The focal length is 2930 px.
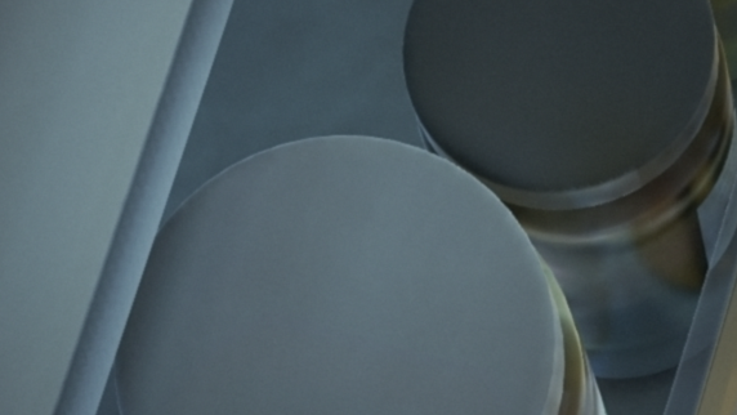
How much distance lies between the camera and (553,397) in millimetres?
516

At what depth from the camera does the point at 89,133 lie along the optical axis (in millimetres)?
483

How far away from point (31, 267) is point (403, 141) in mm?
223

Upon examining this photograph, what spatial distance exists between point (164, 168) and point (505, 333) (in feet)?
0.219

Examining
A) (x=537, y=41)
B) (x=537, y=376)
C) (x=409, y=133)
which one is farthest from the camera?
(x=409, y=133)

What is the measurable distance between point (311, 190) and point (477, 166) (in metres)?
0.035

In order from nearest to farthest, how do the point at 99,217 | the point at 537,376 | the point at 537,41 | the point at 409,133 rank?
the point at 99,217, the point at 537,376, the point at 537,41, the point at 409,133

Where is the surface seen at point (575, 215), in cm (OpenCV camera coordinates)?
(3.9, 0.2, 55.6)

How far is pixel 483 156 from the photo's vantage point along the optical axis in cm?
54.4

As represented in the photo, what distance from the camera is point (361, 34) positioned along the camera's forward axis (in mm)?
700

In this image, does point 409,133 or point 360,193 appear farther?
point 409,133

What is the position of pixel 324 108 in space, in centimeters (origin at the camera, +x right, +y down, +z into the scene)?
(-1.1, -2.3, 69.5)

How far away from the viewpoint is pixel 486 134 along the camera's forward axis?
54.5 centimetres

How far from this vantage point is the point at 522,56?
54.9 centimetres

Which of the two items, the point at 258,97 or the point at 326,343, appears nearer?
the point at 326,343

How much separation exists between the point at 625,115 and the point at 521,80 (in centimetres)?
2.1

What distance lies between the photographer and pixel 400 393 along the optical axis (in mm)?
513

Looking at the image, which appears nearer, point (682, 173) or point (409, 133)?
point (682, 173)

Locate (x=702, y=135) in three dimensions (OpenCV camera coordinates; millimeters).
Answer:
(63, -14, 557)

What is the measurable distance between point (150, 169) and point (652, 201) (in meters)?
0.107

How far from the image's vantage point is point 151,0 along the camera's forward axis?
0.488 m

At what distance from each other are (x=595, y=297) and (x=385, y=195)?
0.087m

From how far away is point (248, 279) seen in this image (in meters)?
0.525
